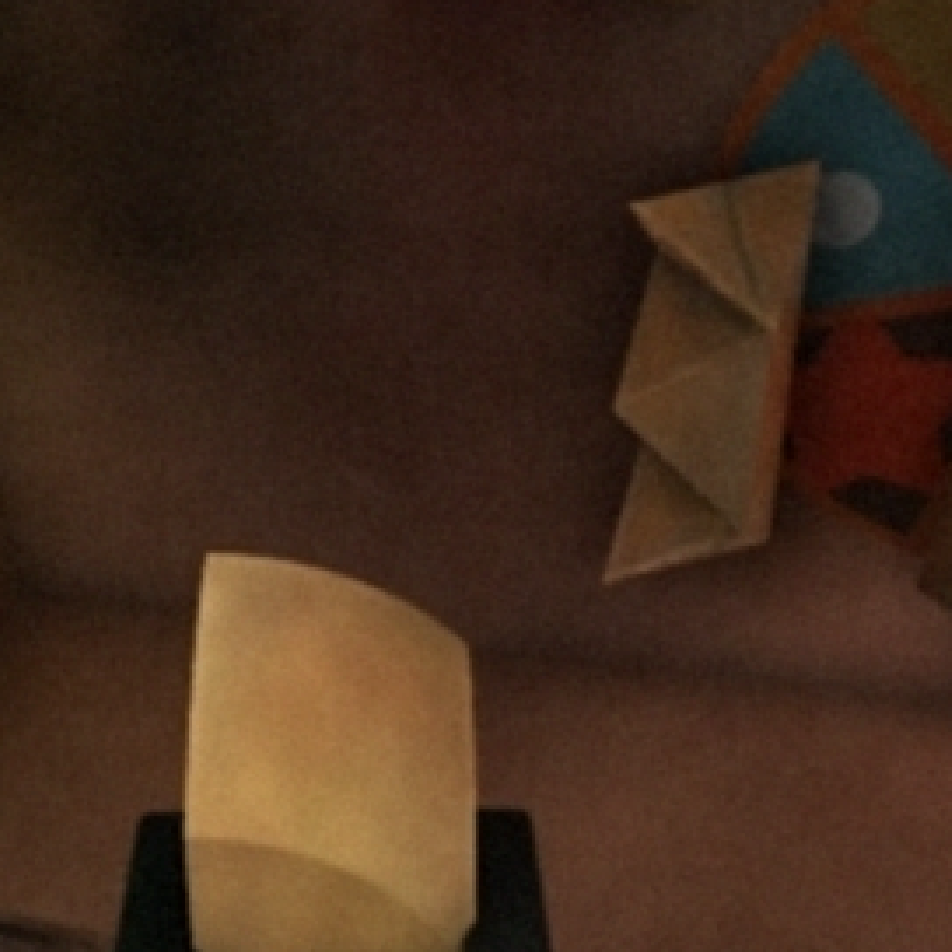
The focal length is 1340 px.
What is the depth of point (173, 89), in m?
0.208
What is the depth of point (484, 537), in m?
0.235
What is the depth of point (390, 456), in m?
0.232
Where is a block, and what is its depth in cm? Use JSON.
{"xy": [743, 274], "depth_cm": 17.2}
